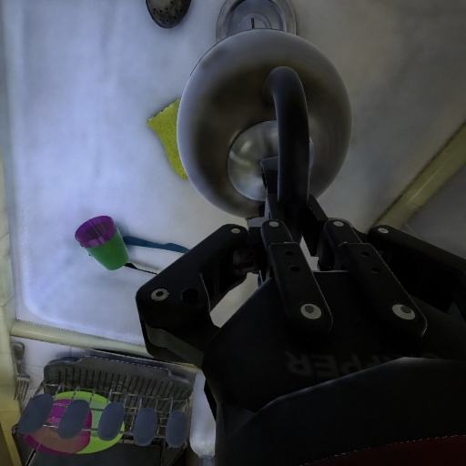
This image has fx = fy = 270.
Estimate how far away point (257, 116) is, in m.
0.214
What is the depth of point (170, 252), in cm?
62.2
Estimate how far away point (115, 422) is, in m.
0.476
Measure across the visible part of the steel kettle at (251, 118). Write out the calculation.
Physical size ≈ 16.2 cm
Edge pixels: (186, 84), (341, 167)
Size in pixels = √((341 - 186)² + (167 - 84)²) = 176 px
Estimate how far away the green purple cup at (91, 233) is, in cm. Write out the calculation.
Physical size ≈ 7.7 cm
Edge pixels: (77, 241), (113, 223)
Size in pixels = √((113 - 77)² + (241 - 223)²) = 40 px
Distance = focal length · physical size / size in pixels = 270 · 7.7 / 40 = 52.0 cm
